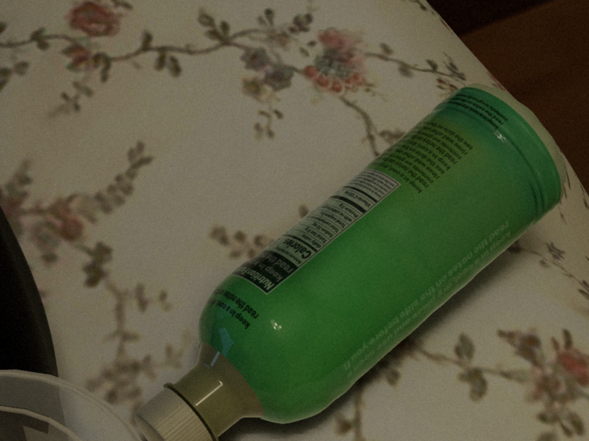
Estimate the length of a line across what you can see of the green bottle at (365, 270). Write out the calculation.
True size ≈ 6.4 cm
Opposite edges: (314, 208), (414, 330)
Apparent size = √((414 - 314)² + (330 - 208)²) = 158 px
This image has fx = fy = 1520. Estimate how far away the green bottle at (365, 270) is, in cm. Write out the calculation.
Depth = focal length × true size / apparent size = 1520 × 6.4 / 158 = 61.6 cm
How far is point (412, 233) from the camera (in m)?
0.604
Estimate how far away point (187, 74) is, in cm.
71.2
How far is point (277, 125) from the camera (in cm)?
70.0
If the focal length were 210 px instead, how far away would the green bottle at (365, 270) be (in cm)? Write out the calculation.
Depth = focal length × true size / apparent size = 210 × 6.4 / 158 = 8.5 cm
